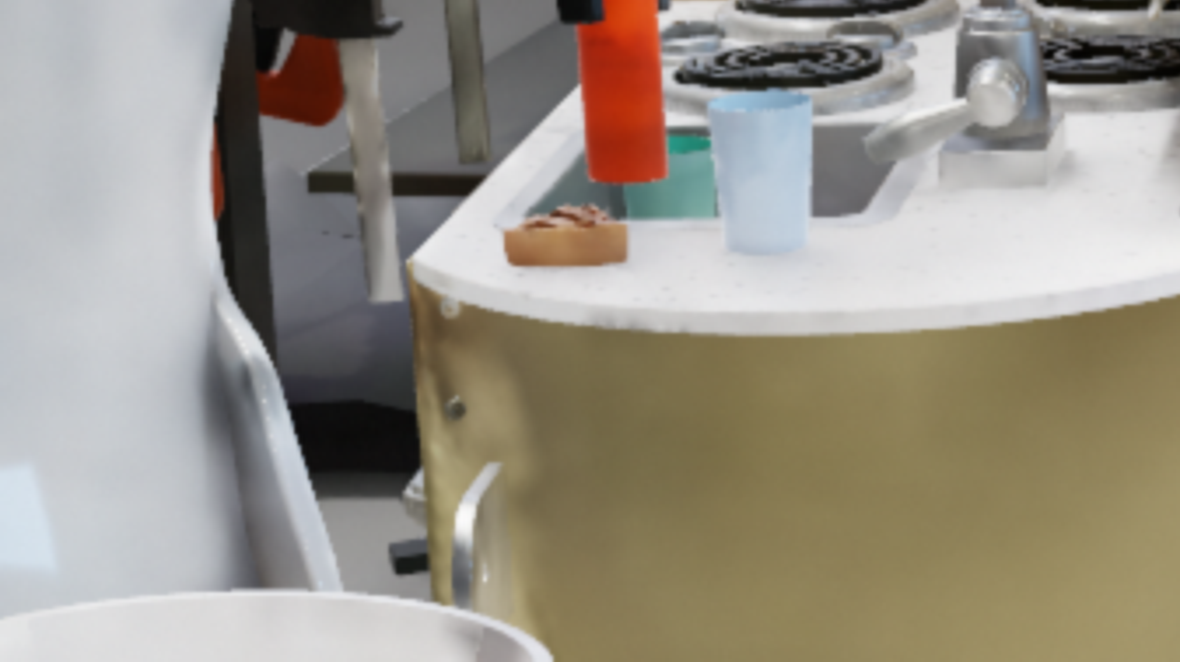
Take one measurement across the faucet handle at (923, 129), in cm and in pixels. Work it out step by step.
True size ≈ 7.9 cm
Opposite edges: (870, 157), (1021, 81)
Size in the image = √((1021 − 870)² + (157 − 81)²) = 169 px
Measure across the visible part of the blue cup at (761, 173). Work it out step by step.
True size ≈ 4.2 cm
Opposite edges: (714, 173), (808, 173)
Size in the image = 808 − 714 = 94 px
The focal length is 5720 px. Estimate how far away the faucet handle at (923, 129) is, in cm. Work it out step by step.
Depth = focal length × true size / size in the image = 5720 × 7.9 / 169 = 267.4 cm
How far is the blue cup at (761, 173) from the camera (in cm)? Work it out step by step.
Depth = focal length × true size / size in the image = 5720 × 4.2 / 94 = 255.6 cm
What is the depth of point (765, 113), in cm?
252.6
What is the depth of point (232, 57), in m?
2.947
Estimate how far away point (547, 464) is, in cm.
262.0
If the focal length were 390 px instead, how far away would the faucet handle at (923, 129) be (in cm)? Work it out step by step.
Depth = focal length × true size / size in the image = 390 × 7.9 / 169 = 18.2 cm
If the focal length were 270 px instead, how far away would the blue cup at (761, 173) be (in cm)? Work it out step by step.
Depth = focal length × true size / size in the image = 270 × 4.2 / 94 = 12.1 cm
